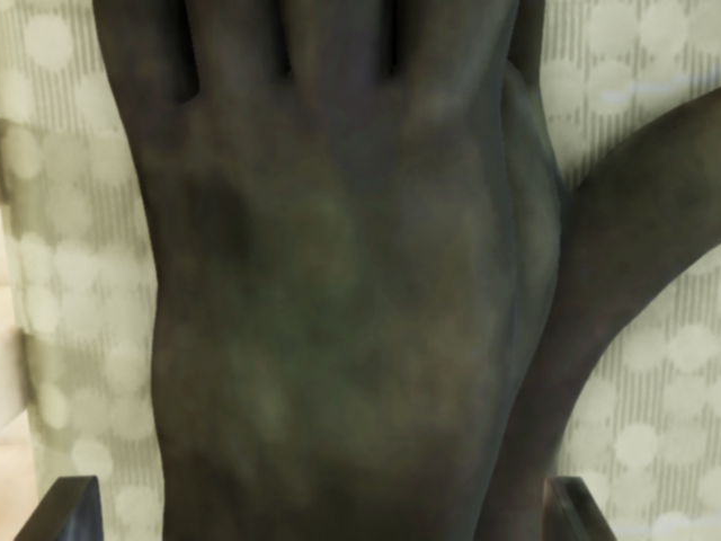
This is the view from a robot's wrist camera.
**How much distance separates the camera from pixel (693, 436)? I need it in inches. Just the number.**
9.6

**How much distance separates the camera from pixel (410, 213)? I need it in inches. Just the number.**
6.4

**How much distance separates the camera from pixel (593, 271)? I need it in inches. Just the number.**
8.2

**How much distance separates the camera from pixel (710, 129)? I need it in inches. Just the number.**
7.9

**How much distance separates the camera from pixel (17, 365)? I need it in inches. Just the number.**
9.6

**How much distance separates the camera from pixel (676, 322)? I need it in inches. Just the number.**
9.3

